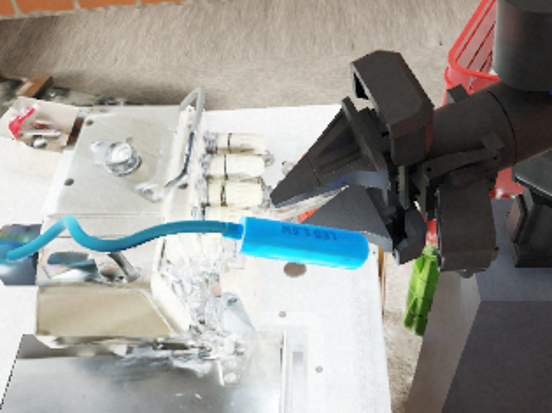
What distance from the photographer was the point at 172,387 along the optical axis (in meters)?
0.420

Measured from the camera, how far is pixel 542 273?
61.2 centimetres

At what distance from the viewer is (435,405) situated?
782 millimetres

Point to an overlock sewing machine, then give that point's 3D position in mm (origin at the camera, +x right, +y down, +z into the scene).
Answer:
[144,315], at (-89, 74, 378)

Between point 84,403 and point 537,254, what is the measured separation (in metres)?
0.442

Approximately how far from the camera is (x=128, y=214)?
1.327ft

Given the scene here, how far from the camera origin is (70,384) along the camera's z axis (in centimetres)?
42.4

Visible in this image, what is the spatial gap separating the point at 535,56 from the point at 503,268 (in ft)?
0.979

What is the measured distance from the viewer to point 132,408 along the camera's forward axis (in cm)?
40.8

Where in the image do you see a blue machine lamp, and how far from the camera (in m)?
(333, 254), 0.360 m

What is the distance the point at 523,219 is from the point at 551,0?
0.284 m

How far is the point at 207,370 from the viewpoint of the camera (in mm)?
431

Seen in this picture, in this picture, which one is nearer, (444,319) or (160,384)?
(160,384)

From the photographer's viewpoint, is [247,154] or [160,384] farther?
[247,154]

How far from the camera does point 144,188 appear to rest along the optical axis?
422mm

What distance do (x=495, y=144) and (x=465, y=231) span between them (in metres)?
0.064

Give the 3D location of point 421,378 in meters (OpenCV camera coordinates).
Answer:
(0.206, 0.262, 0.885)

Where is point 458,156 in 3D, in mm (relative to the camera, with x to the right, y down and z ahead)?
(110, -26, 402)
